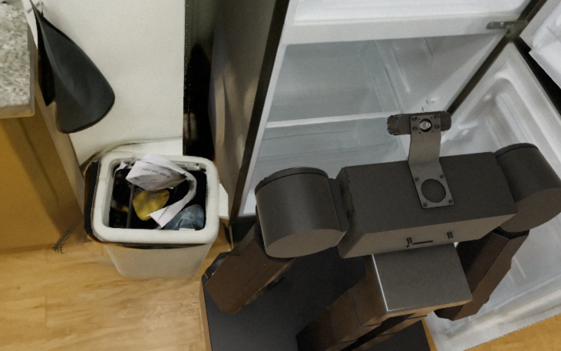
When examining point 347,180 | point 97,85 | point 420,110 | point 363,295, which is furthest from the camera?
point 420,110

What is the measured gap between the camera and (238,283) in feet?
3.331

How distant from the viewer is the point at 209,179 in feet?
4.815

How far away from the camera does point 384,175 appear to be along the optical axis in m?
0.836

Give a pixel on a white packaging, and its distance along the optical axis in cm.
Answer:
(161, 177), 139.9 cm

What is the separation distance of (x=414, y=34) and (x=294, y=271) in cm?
77.1

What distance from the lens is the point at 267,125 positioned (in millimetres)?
1498

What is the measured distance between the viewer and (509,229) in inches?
37.06

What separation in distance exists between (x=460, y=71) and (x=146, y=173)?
2.654ft

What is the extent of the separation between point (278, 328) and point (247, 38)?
30.78 inches

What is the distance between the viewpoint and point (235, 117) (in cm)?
144.9

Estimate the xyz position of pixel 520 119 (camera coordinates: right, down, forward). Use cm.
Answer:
(48.1, -11.2, 109.9)

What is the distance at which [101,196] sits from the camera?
4.546 feet

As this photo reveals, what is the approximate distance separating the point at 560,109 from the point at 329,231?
1.853 feet

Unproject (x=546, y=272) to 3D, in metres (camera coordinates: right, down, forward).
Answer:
(0.579, 0.210, 1.195)

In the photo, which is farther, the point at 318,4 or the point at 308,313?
the point at 308,313

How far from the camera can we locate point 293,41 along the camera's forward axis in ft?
3.419
